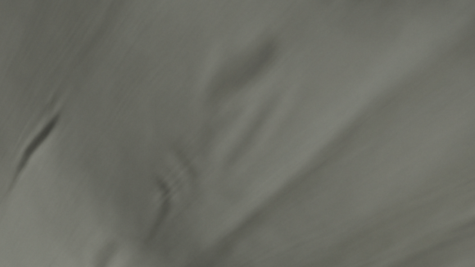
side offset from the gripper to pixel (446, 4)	7.0 centimetres right
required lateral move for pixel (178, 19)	Left
